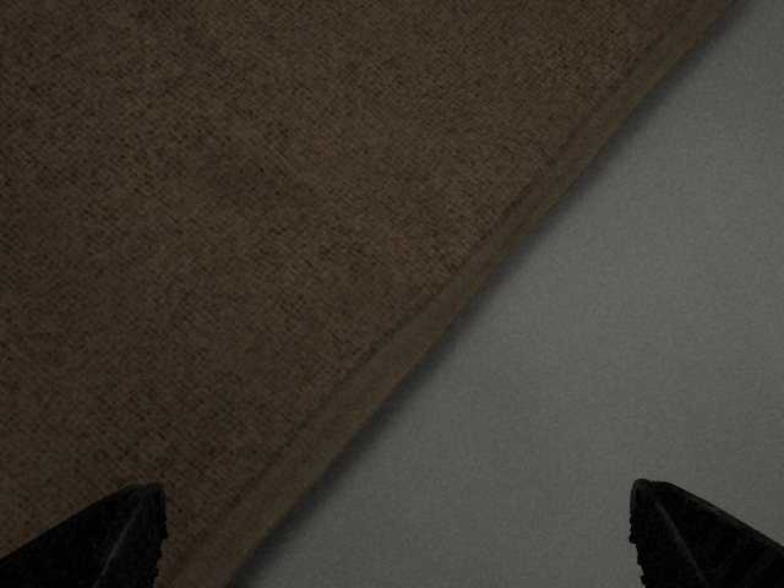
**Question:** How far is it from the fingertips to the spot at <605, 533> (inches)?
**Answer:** 5.7

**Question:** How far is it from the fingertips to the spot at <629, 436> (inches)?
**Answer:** 6.1

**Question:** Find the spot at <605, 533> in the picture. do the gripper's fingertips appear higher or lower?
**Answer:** higher

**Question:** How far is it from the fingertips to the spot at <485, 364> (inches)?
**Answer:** 5.4

